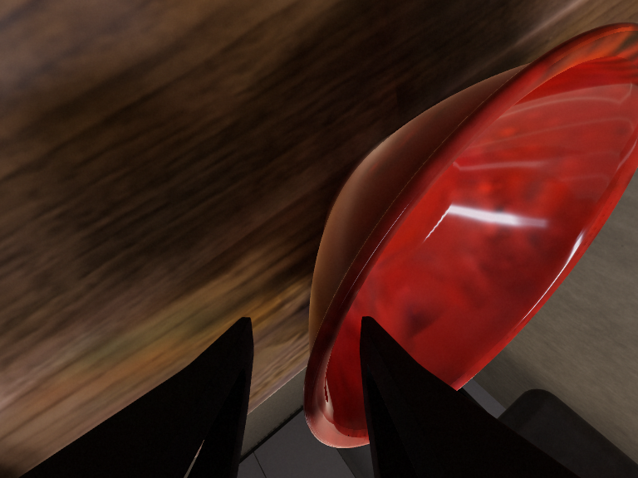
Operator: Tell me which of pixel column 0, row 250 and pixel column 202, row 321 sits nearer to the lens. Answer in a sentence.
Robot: Between pixel column 0, row 250 and pixel column 202, row 321, the one more in the foreground is pixel column 0, row 250.
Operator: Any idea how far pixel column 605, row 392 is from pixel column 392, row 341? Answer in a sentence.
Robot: Taking depth into account, pixel column 605, row 392 and pixel column 392, row 341 are 178.2 centimeters apart.
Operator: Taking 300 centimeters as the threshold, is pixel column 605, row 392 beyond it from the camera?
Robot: no
